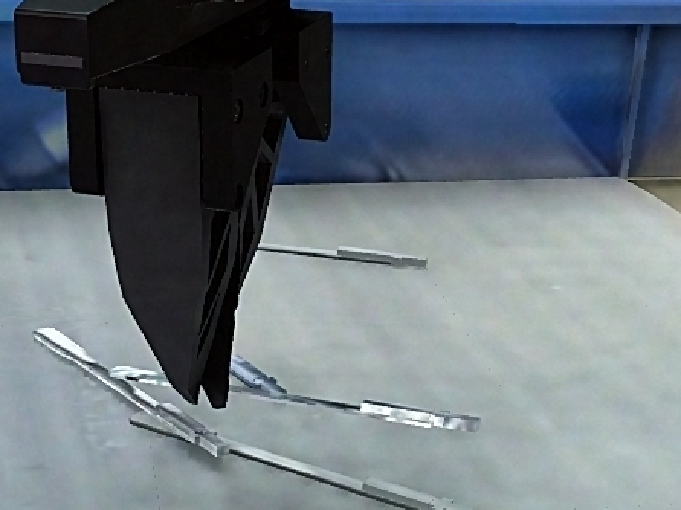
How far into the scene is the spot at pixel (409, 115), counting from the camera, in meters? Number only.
0.655
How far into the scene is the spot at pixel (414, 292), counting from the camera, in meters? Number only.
0.552
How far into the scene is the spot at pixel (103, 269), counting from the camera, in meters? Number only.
0.560
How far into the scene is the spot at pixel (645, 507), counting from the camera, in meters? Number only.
0.419
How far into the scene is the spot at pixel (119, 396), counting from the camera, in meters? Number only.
0.467
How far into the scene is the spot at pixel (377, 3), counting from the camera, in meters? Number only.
0.626
